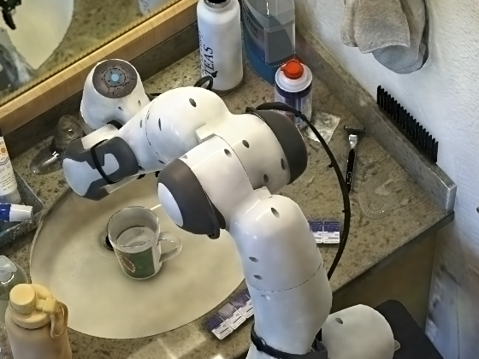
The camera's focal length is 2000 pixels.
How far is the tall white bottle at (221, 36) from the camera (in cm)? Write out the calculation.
True size ~ 7.3 cm
Opposite edges: (199, 38), (241, 36)
Apparent size = sqrt((241 - 199)**2 + (38 - 36)**2) = 42 px
Depth = focal length * true size / apparent size = 2000 * 7.3 / 42 = 347.6 cm
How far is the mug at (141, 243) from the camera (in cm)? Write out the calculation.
True size ~ 12.8 cm
Opposite edges: (114, 213), (161, 264)
Apparent size = sqrt((161 - 114)**2 + (264 - 213)**2) = 69 px
Depth = focal length * true size / apparent size = 2000 * 12.8 / 69 = 371.0 cm
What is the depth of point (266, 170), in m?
2.72
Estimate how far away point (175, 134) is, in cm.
277.5
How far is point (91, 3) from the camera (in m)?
3.37
